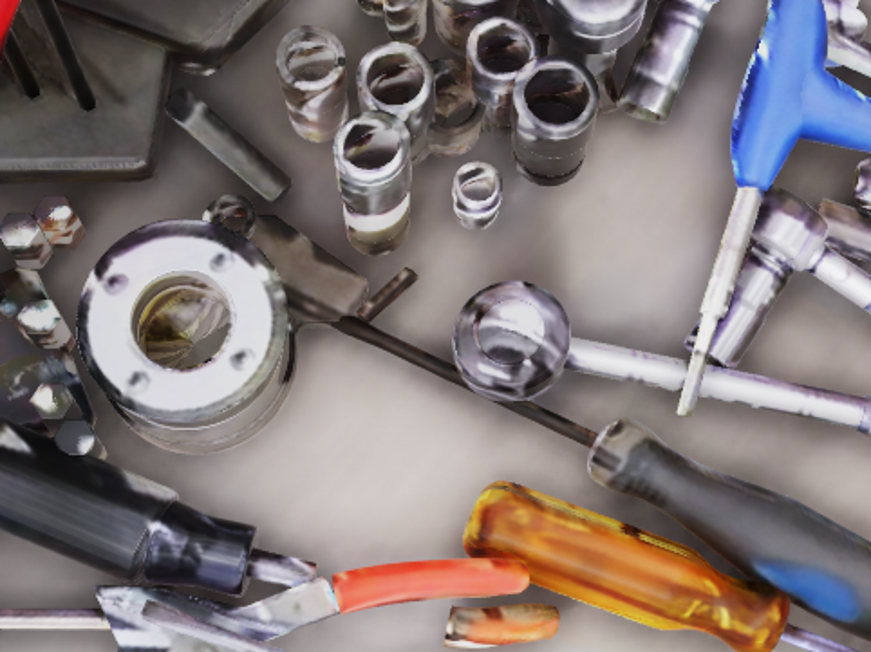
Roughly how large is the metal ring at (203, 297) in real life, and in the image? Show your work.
True size ≈ 8.4 cm
Edges: (123, 236), (260, 431)
Size in the image = √((260 − 123)² + (431 − 236)²) = 238 px
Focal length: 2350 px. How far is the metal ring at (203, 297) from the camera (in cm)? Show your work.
Depth = focal length × true size ÷ size in the image = 2350 × 8.4 ÷ 238 = 82.9 cm
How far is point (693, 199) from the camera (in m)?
0.87
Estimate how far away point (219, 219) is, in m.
0.84
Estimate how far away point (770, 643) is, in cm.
80.3
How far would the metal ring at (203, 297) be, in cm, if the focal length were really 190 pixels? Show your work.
Depth = focal length × true size ÷ size in the image = 190 × 8.4 ÷ 238 = 6.7 cm
